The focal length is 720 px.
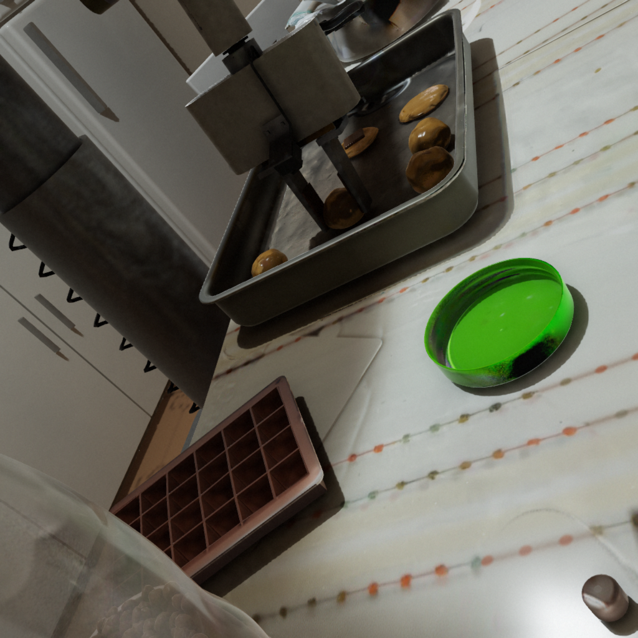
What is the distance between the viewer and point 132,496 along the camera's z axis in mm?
590

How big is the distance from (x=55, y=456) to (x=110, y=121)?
1.13 meters

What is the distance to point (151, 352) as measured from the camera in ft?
3.31

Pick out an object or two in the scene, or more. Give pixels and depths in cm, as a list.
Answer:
- green jar lid (483,314): 51.2 cm
- small brown cylinder (598,601): 31.0 cm
- dough ball (341,208): 71.6 cm
- ice cube tray (264,480): 50.4 cm
- plain flat tan dough disc (430,99): 81.9 cm

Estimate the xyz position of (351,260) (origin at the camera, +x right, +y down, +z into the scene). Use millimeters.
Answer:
(29, -51, 634)

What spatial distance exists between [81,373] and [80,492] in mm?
352

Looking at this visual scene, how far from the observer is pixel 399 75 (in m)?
0.93

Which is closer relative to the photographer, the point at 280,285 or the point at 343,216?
the point at 280,285

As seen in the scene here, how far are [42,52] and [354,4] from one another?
1607 millimetres

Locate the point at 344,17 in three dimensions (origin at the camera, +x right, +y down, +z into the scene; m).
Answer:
(0.036, -0.425, 1.016)

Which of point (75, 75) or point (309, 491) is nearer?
point (309, 491)

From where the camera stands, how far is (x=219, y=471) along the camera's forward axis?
1.836ft

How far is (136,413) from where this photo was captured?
2.27m

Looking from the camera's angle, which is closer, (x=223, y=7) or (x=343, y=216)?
(x=223, y=7)

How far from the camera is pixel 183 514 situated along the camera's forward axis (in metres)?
0.53

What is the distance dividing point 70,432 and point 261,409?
1636 mm

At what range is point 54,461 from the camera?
6.500ft

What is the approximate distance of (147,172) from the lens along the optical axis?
2492 millimetres
